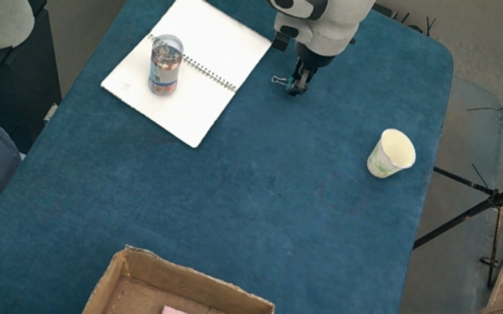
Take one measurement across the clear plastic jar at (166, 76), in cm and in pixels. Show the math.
Physical size ≈ 5.1 cm
Endpoints: (149, 73), (177, 79)
Apparent size = √((177 − 149)² + (79 − 73)²) = 29 px
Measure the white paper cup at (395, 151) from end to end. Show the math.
Physical size ≈ 9.8 cm
Endpoints: (381, 178), (405, 135)
Apparent size = √((405 − 381)² + (178 − 135)²) = 49 px
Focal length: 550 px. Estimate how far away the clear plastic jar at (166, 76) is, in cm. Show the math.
Distance from the camera = focal length × physical size / apparent size = 550 × 5.1 / 29 = 96.7 cm
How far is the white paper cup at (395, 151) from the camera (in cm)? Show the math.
Distance from the camera = focal length × physical size / apparent size = 550 × 9.8 / 49 = 110.0 cm
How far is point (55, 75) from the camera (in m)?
1.253
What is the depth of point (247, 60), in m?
1.114
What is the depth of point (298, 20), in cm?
90.7
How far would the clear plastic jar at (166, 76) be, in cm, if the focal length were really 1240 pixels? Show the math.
Distance from the camera = focal length × physical size / apparent size = 1240 × 5.1 / 29 = 218.1 cm
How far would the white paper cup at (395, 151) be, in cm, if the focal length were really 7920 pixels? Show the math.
Distance from the camera = focal length × physical size / apparent size = 7920 × 9.8 / 49 = 1584.0 cm
